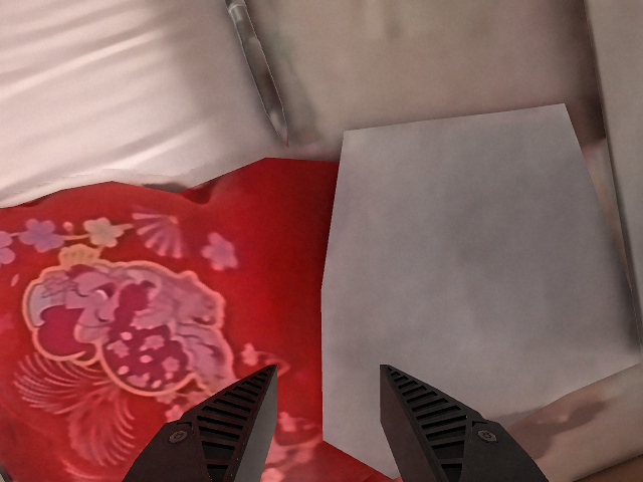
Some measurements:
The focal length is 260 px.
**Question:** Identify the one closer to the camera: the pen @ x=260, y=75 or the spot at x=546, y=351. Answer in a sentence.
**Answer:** Pretty sure it's the pen @ x=260, y=75.

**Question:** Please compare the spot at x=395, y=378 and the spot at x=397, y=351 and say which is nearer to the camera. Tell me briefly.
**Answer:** Going with the spot at x=395, y=378.

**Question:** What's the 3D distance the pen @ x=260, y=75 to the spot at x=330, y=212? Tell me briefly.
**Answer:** Somewhere around 8.6 centimetres.

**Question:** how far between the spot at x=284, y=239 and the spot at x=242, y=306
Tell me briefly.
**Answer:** approx 4.9 centimetres

